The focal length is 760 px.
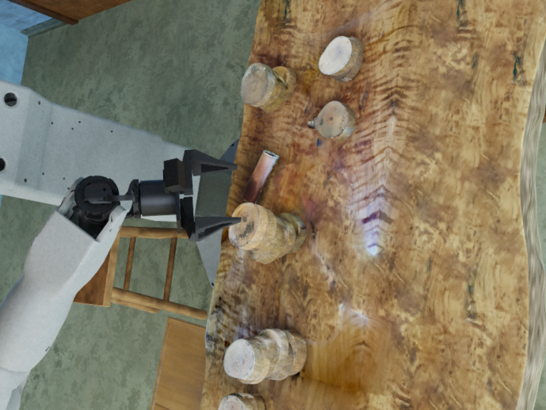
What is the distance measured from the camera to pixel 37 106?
4.746 feet

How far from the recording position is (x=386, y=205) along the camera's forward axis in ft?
4.05

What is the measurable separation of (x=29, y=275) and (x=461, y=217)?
67.5 centimetres

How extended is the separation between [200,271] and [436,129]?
1.82 metres

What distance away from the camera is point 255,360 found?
1.22m

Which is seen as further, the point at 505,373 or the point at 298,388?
the point at 298,388

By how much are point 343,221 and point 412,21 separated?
352 mm

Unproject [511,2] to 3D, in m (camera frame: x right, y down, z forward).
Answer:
(0.356, -0.302, 1.137)

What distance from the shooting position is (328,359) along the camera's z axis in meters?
1.26

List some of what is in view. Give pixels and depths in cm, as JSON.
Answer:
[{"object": "wood slice", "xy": [282, 339], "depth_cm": 126.8}]

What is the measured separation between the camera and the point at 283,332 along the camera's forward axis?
131.8 centimetres

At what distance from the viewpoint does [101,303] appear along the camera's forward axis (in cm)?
252.8

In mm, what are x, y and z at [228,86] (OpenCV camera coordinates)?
(-174, -461, 2975)

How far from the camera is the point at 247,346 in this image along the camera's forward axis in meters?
1.23

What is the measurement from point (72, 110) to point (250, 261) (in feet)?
1.56

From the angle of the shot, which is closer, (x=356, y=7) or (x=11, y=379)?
(x=11, y=379)

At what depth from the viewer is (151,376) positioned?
2.99 metres
